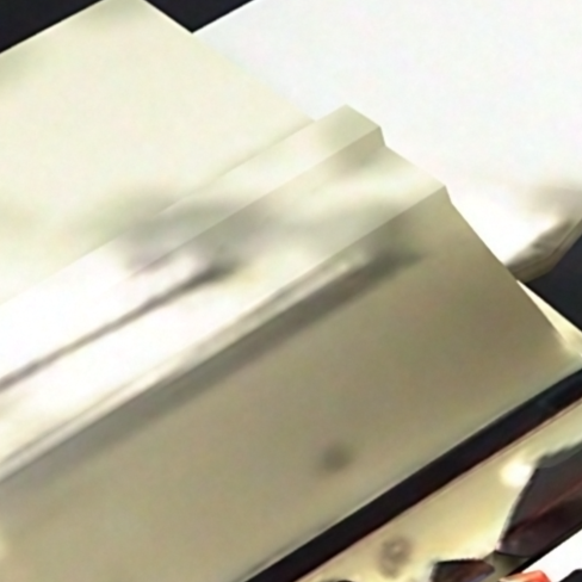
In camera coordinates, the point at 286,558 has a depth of 167 cm.
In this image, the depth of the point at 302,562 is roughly 167 cm.
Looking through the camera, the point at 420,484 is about 172 cm away.
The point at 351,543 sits 168 cm from the camera.
